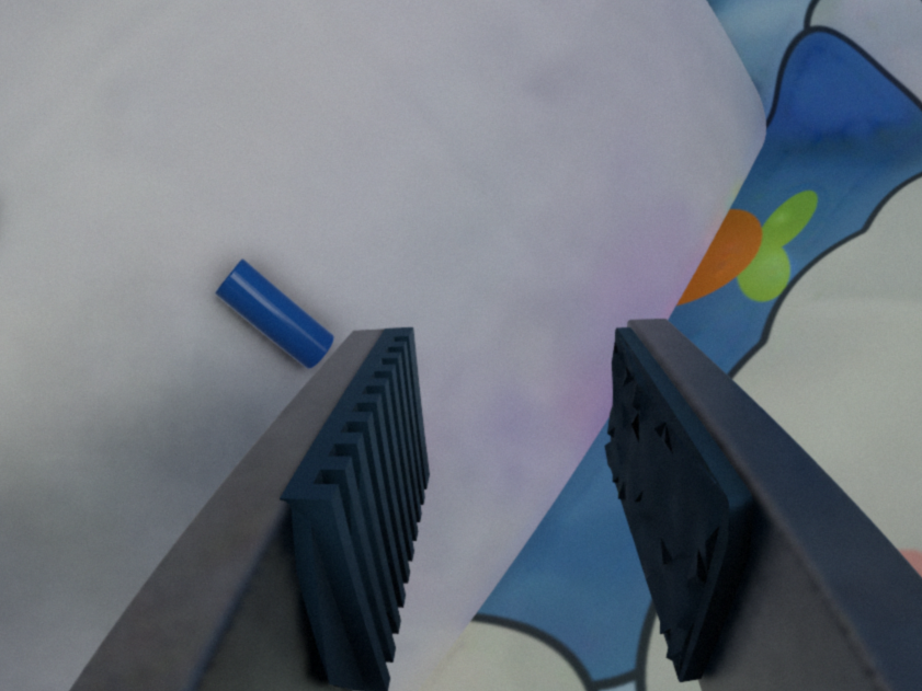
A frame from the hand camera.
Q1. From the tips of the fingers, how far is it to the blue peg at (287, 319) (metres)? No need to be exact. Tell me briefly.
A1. About 0.11 m.

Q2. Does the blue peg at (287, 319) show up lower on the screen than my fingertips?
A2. No.

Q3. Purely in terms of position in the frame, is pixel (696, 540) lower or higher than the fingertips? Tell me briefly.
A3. In the frame, pixel (696, 540) appears lower than the fingertips.

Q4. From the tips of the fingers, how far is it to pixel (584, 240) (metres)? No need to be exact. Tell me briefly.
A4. About 0.17 m.

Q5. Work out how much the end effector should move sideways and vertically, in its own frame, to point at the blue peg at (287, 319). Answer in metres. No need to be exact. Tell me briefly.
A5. You'd move 0.07 m left and 0.01 m down.

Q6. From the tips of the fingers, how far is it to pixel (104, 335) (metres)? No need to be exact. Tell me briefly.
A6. About 0.14 m.

